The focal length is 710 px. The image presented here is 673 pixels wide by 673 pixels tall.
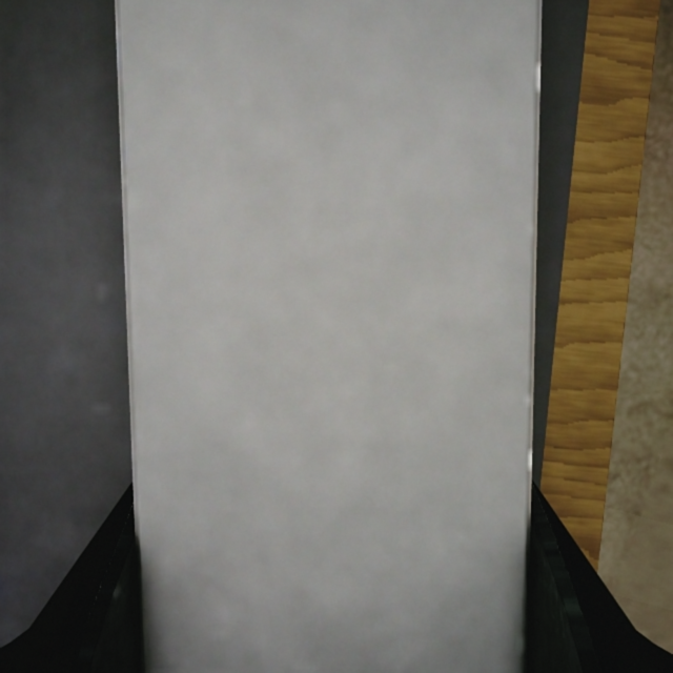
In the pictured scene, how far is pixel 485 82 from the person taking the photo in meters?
0.066

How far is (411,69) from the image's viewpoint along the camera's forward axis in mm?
66

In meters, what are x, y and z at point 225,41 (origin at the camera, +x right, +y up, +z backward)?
(-0.010, 0.027, -0.066)

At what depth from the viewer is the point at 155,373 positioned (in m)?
0.069

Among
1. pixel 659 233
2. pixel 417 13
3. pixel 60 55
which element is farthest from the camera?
pixel 659 233

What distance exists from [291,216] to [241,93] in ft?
0.040

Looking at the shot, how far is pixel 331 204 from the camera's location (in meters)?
0.067

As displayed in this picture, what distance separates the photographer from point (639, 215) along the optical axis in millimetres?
360

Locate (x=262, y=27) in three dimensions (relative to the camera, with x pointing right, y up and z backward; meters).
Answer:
(-0.007, 0.029, -0.066)

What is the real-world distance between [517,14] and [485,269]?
24 millimetres

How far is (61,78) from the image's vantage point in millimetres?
119

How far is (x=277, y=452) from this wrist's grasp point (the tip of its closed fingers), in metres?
0.021

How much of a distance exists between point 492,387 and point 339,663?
3.2 centimetres

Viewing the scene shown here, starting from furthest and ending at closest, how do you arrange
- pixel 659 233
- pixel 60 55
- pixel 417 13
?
1. pixel 659 233
2. pixel 60 55
3. pixel 417 13

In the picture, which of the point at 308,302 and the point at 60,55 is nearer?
the point at 308,302

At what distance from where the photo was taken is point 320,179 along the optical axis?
67mm

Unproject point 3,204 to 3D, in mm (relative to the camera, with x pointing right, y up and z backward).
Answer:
(-57, 22, -121)

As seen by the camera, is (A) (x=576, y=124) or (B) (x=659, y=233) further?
(B) (x=659, y=233)

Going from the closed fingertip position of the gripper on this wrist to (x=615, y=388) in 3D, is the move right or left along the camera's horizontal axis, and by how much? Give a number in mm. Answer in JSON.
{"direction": "right", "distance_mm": 49}

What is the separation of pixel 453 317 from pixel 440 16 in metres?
0.028

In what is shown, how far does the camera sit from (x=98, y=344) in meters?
0.123

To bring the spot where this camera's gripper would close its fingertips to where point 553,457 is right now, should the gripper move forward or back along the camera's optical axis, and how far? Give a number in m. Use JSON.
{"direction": "forward", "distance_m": 0.036}

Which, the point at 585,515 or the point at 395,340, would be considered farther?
the point at 585,515

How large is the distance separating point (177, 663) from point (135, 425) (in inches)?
0.98

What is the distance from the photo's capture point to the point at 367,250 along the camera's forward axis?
68 millimetres

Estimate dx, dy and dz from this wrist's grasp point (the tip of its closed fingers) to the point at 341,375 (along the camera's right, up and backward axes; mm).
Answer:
(1, 10, 21)
